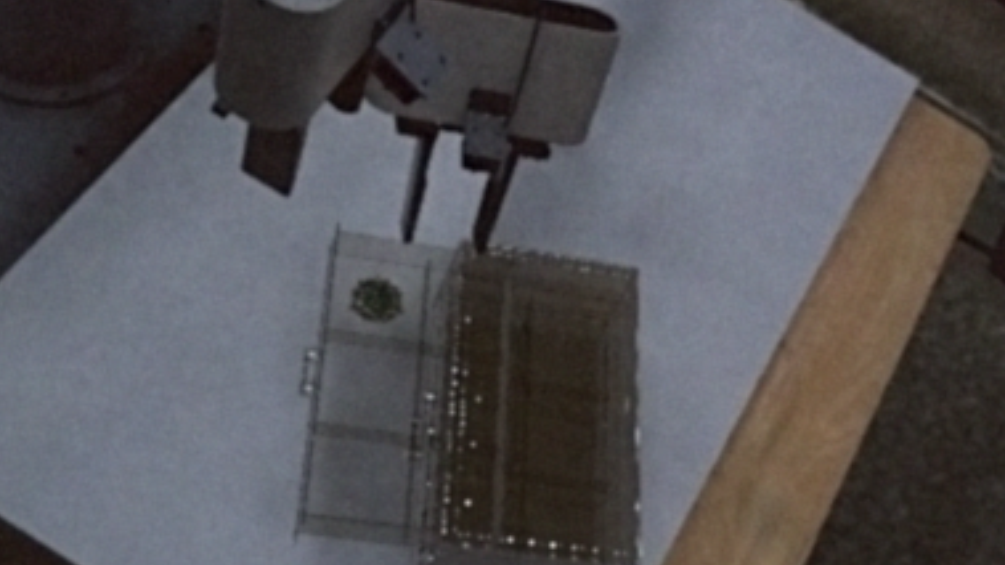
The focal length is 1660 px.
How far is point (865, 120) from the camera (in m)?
1.502
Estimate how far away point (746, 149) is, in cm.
143.9
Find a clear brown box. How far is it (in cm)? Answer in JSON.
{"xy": [523, 372], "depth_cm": 113.0}
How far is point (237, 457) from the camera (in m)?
1.140
